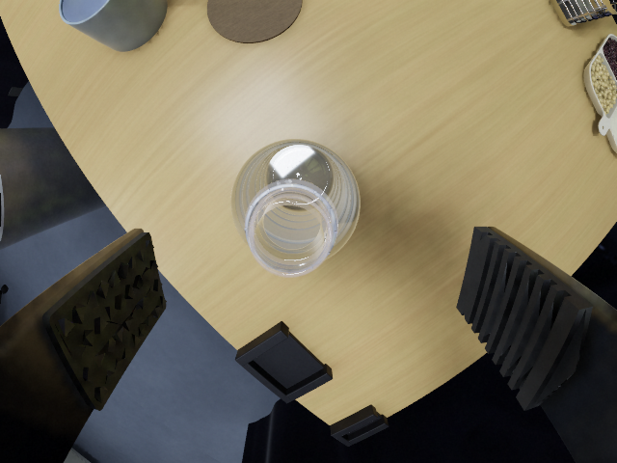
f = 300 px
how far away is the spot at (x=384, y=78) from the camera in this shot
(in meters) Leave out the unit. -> 0.275
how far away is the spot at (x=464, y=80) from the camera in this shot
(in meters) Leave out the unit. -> 0.273
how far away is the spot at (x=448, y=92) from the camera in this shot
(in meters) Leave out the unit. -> 0.277
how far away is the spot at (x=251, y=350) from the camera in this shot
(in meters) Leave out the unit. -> 0.332
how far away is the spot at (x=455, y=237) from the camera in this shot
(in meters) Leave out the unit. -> 0.321
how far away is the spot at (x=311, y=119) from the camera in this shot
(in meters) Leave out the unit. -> 0.286
